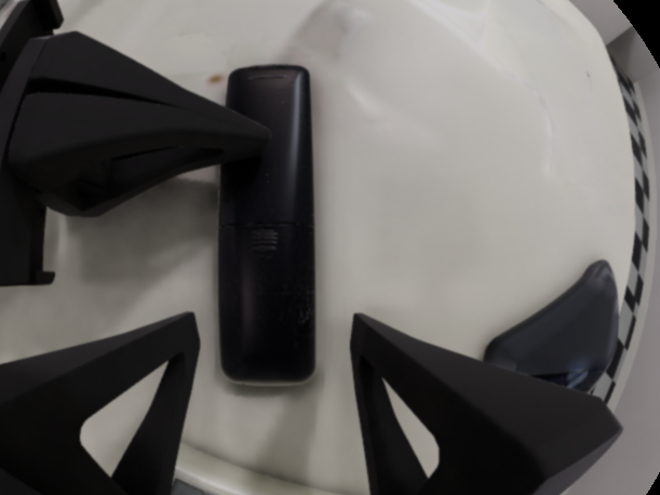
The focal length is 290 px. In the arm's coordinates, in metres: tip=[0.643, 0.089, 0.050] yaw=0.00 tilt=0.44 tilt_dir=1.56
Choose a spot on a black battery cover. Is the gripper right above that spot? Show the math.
Black battery cover: pixel (280, 291)
Going straight down, the gripper lands at: (273, 328)
Error right in the picture: about 0.002 m
Error up in the picture: about 0.013 m
Picture right, in the arm's axes = (cos(yaw), sin(yaw)) = (cos(0.00), sin(0.00)) = (1.000, 0.000)
Picture up, in the arm's axes = (-sin(yaw), cos(yaw)) = (0.000, 1.000)
Move = error right * picture right + error up * picture up = 0.002 * (1.000, 0.000) + 0.013 * (0.000, 1.000) = (0.002, 0.013) m
Target = tip + move = (0.643, 0.089) + (0.002, 0.013) = (0.645, 0.102) m
Distance to move = sqrt(0.002^2 + 0.013^2) = 0.013 m
Lined up (within 0.02 m)? 0.013 < 0.02, so yes
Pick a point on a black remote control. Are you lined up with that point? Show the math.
Black remote control: pixel (247, 184)
Going straight down, the gripper lands at: (273, 328)
Error right in the picture: about -0.010 m
Error up in the picture: about 0.052 m
Picture right, in the arm's axes = (cos(yaw), sin(yaw)) = (cos(0.00), sin(0.00)) = (1.000, 0.000)
Picture up, in the arm's axes = (-sin(yaw), cos(yaw)) = (0.000, 1.000)
Move = error right * picture right + error up * picture up = -0.010 * (1.000, 0.000) + 0.052 * (0.000, 1.000) = (-0.010, 0.052) m
Target = tip + move = (0.643, 0.089) + (-0.010, 0.052) = (0.633, 0.141) m
Distance to move = sqrt((-0.010)^2 + 0.052^2) = 0.053 m
Lined up (within 0.02 m)? 0.053 >= 0.02, so no
